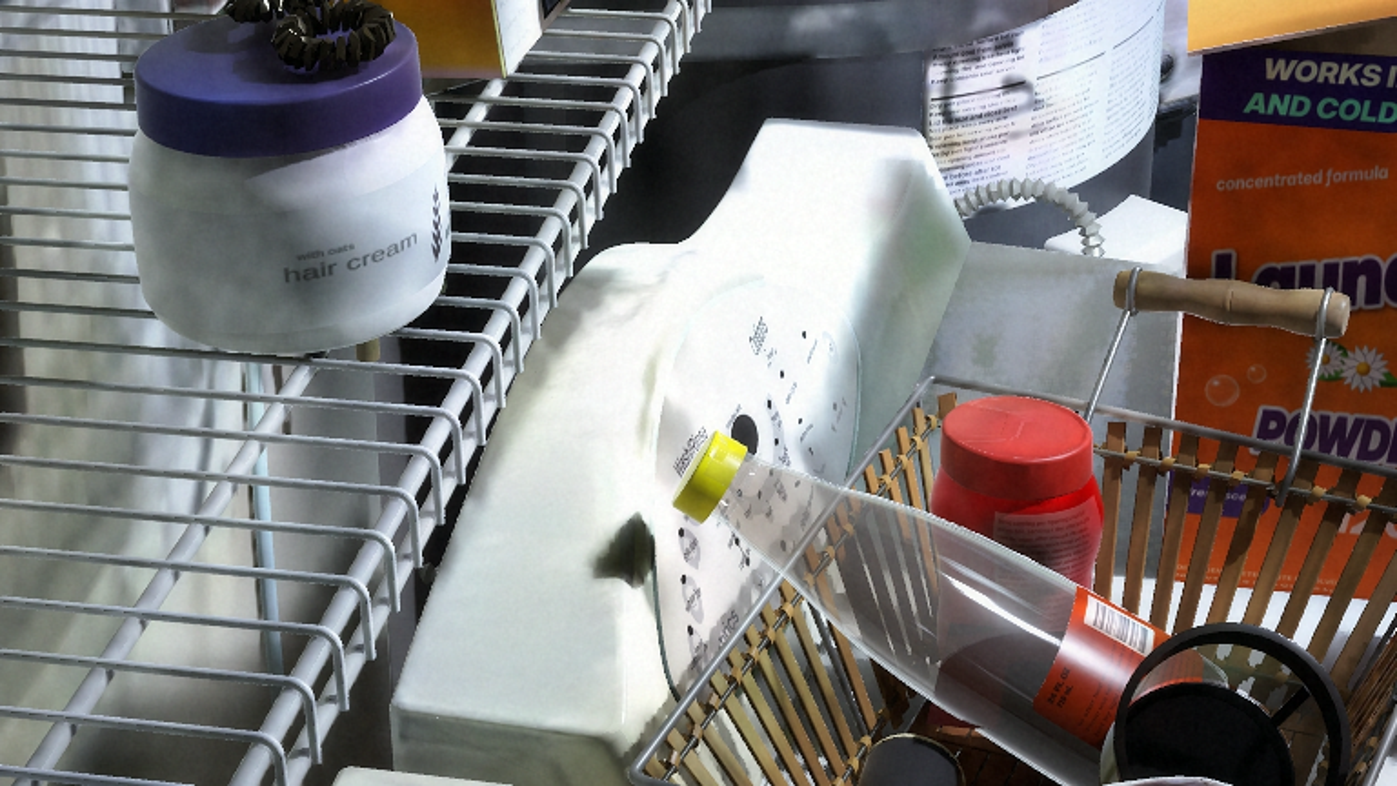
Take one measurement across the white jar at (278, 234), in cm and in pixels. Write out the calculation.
Physical size ≈ 9.9 cm
Opposite edges: (134, 251), (449, 215)
Apparent size = √((449 - 134)² + (251 - 215)²) = 317 px
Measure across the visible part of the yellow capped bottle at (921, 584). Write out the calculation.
Physical size ≈ 6.6 cm
Opposite edges: (882, 665), (952, 522)
Apparent size = √((952 - 882)² + (665 - 522)²) = 159 px
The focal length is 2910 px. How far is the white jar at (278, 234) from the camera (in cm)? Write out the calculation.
Depth = focal length × physical size / apparent size = 2910 × 9.9 / 317 = 90.9 cm
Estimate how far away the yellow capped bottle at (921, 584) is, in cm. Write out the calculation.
Depth = focal length × physical size / apparent size = 2910 × 6.6 / 159 = 120.8 cm
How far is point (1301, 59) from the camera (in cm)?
125.5
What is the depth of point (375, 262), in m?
0.896
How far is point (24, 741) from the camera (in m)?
1.436
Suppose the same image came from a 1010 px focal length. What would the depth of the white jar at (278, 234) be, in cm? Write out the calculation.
Depth = focal length × physical size / apparent size = 1010 × 9.9 / 317 = 31.5 cm
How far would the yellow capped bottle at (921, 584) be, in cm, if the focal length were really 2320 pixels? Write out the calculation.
Depth = focal length × physical size / apparent size = 2320 × 6.6 / 159 = 96.3 cm
